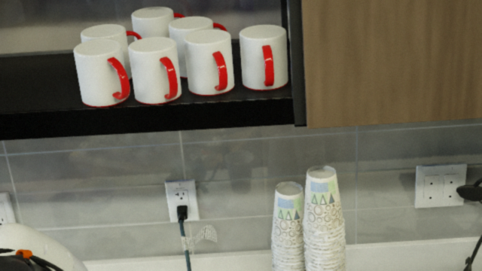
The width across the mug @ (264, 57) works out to 8.0 centimetres.
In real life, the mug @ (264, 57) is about 12.0 centimetres long.
